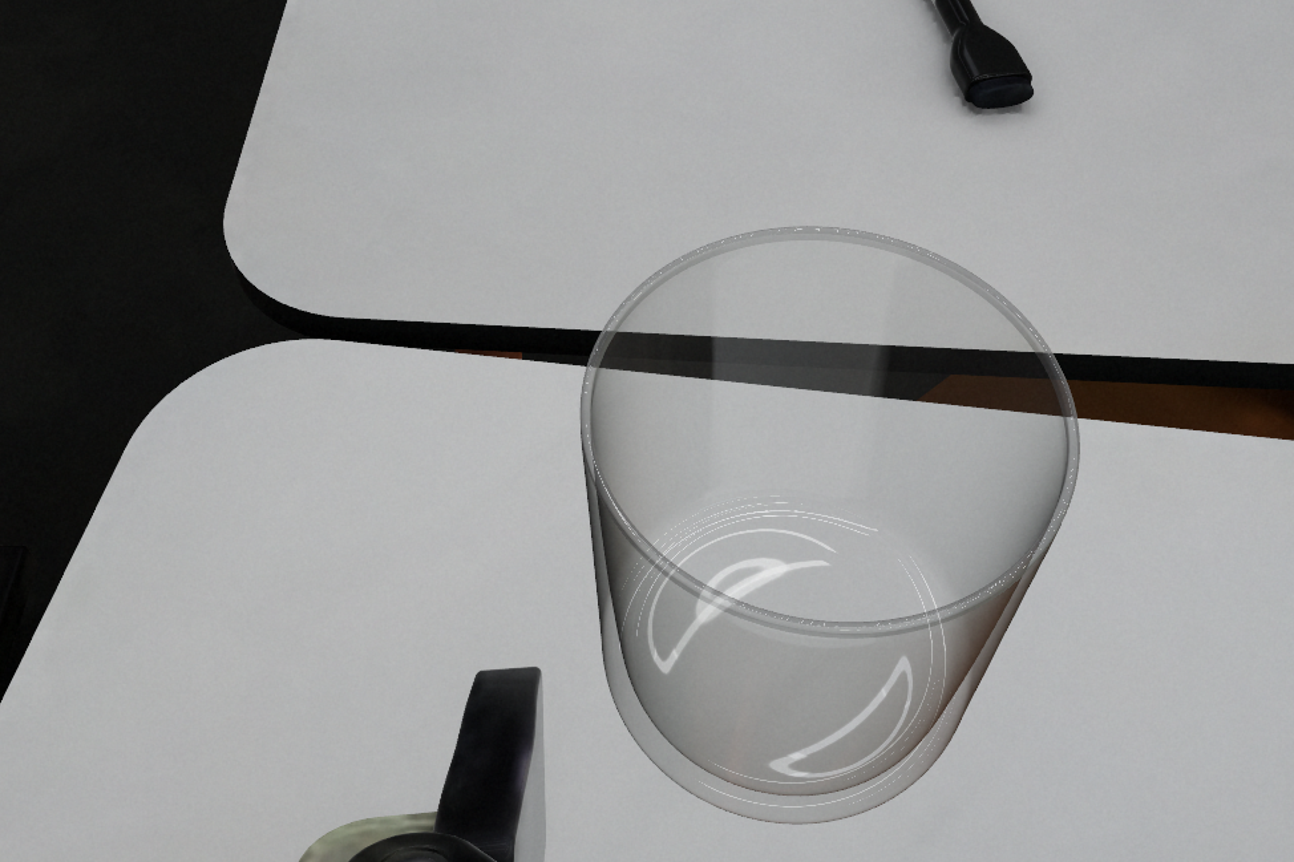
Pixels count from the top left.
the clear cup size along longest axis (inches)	4.3
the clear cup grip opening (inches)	3.1
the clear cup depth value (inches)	11.8
